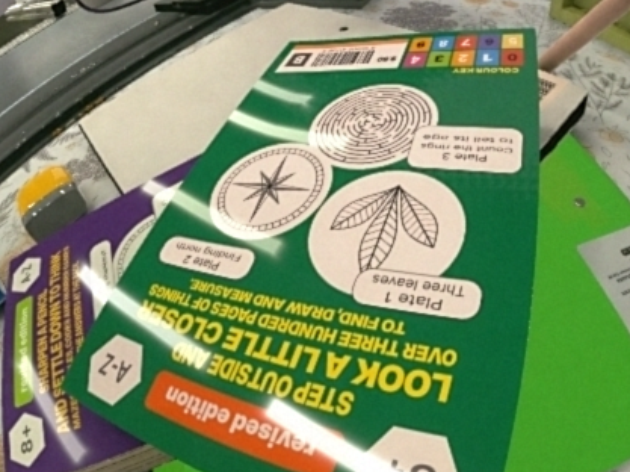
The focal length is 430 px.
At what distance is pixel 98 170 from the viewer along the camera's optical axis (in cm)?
28.9

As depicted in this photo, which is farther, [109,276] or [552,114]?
[552,114]

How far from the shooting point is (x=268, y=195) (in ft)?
0.48

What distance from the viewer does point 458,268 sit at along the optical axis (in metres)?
0.11

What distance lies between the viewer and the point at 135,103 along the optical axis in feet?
1.06

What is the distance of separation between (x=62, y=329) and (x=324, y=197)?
127 mm

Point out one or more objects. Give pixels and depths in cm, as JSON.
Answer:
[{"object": "green book", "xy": [337, 259], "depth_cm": 12.2}]

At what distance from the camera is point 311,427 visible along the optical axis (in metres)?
0.09

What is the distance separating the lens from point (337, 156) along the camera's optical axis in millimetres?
150

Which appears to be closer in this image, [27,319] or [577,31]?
[27,319]

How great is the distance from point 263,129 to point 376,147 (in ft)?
0.17

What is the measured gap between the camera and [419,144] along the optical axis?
0.466 ft

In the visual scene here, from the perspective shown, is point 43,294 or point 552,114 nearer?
point 43,294

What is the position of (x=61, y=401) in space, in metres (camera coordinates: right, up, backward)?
(-0.100, -0.065, -0.142)

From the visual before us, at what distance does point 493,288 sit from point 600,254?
10.3cm

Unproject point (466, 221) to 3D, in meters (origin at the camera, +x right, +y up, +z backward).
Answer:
(0.042, 0.004, -0.117)

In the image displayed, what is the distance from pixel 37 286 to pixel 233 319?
132 millimetres

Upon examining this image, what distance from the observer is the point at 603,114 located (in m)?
0.25
